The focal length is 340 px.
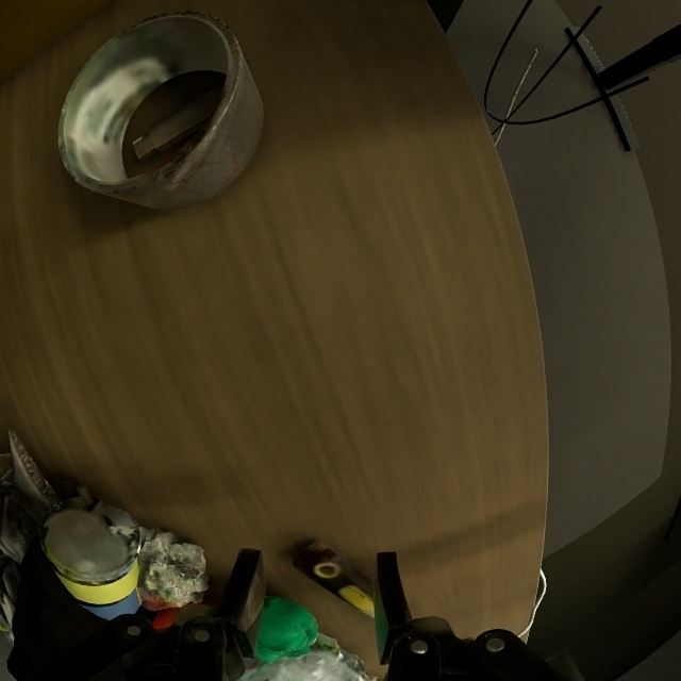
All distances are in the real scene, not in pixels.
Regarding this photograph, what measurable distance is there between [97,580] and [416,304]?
0.242 metres

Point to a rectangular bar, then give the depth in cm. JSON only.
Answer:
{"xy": [356, 591], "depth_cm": 18.3}

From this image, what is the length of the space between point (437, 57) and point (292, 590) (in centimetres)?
35.4

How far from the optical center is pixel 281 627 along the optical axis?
6.65 inches

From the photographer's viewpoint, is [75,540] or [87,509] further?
[87,509]

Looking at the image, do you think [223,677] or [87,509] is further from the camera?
[87,509]

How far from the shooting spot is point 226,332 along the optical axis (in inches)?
6.26

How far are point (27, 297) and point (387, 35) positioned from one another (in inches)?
10.42

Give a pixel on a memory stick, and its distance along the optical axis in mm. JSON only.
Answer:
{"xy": [153, 142], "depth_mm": 130}

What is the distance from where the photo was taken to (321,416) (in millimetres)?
170

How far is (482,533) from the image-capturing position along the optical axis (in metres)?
0.194

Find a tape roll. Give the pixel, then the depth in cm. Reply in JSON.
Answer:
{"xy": [111, 104], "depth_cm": 11.1}

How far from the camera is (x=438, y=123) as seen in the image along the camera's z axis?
0.140 m

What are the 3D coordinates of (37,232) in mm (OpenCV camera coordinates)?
(-187, -67, 141)

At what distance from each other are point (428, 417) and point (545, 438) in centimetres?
8.5

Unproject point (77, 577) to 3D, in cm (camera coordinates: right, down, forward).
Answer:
(-15.4, 13.8, 11.9)

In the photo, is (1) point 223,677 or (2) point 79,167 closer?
(1) point 223,677

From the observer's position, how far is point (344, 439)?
17.3 centimetres

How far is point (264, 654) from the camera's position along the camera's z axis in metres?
0.170

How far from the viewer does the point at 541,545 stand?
0.666 ft

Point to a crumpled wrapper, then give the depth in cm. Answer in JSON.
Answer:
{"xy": [160, 557], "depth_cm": 17.0}
